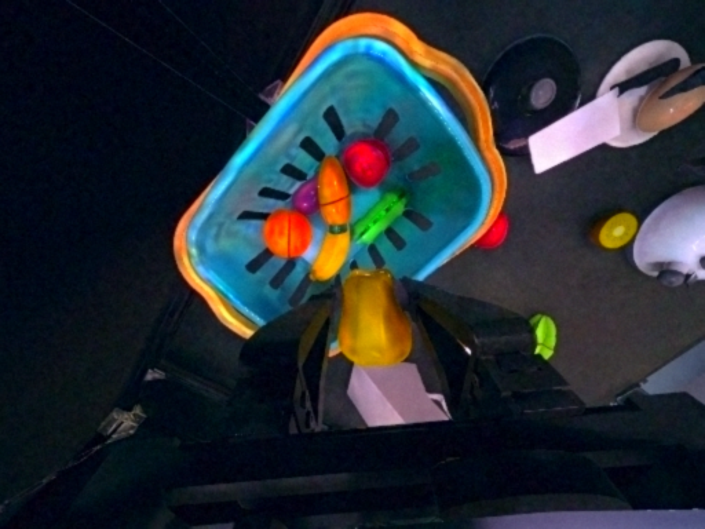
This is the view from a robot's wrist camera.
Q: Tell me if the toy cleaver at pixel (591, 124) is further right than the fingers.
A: Yes.
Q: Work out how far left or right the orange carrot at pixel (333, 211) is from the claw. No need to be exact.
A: Left: 1 in.
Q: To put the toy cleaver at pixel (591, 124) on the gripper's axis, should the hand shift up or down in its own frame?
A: Up.
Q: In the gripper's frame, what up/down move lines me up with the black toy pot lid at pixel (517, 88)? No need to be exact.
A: Up: 5 in.
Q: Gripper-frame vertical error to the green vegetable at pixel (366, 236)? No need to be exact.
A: Down: 1 in.
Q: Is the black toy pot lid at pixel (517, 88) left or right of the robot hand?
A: Right.
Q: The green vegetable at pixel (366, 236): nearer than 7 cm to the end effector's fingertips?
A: No.
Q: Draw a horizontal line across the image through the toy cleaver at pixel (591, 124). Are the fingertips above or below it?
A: Below.
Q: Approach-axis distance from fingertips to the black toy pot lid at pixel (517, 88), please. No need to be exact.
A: 7 in.
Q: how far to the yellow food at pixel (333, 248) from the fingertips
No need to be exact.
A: 6 in.
